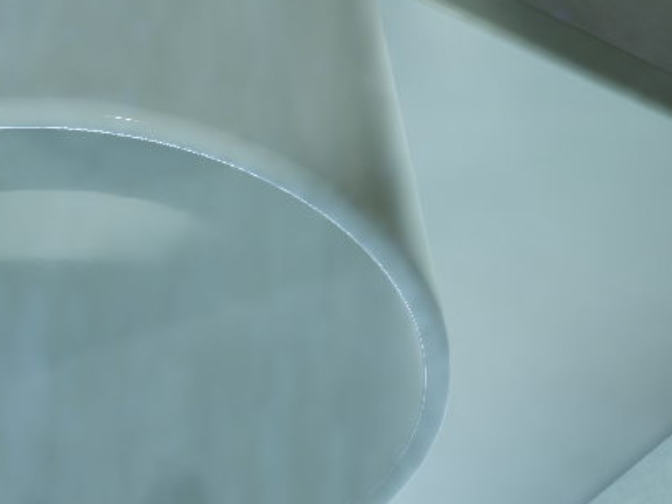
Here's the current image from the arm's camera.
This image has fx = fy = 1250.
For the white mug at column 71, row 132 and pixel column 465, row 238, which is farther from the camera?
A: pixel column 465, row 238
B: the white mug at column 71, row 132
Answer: A
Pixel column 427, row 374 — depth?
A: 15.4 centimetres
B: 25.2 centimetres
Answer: A
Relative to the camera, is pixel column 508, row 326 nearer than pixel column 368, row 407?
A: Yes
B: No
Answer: B
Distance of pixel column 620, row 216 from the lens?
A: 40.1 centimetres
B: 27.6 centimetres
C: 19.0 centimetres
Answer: B
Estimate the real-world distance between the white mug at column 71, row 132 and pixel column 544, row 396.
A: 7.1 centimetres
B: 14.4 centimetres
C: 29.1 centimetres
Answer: B
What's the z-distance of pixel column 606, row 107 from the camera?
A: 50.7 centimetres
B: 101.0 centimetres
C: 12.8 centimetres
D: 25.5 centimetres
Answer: D
